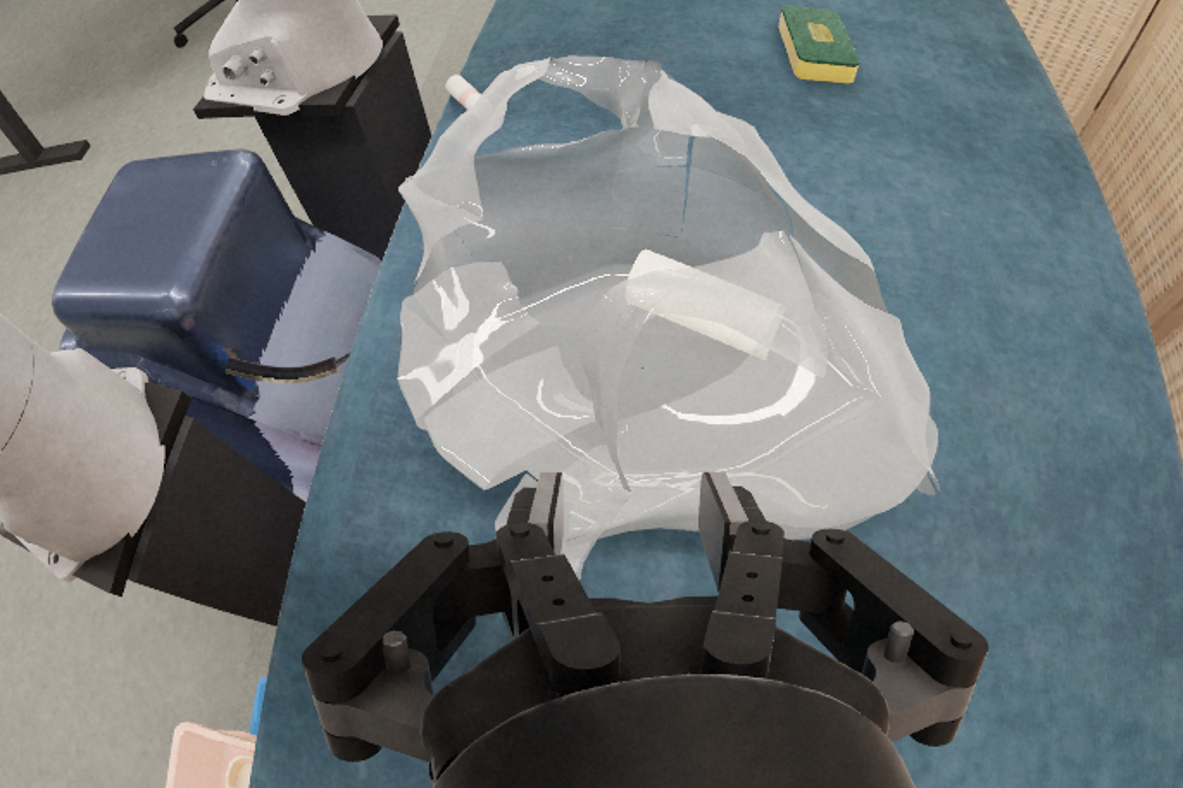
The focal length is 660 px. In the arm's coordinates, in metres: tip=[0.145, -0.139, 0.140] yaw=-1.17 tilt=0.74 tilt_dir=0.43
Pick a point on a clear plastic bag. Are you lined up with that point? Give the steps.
Clear plastic bag: at (494, 330)
Spot straight below the gripper: (624, 601)
Gap right in the image ≈ -0.070 m
Gap up in the image ≈ 0.134 m
Image right, in the arm's axes = (cos(yaw), sin(yaw)) = (cos(-1.17), sin(-1.17)) = (0.390, -0.921)
Image up, in the arm's axes = (-sin(yaw), cos(yaw)) = (0.921, 0.390)
Move = gap right * image right + gap up * image up = -0.070 * (0.390, -0.921) + 0.134 * (0.921, 0.390) = (0.096, 0.117) m
New position = tip + move = (0.145, -0.139) + (0.096, 0.117) = (0.241, -0.022) m
Length of the move = sqrt(0.096^2 + 0.117^2) = 0.151 m
Lined up (within 0.02 m)? 0.151 >= 0.02, so no
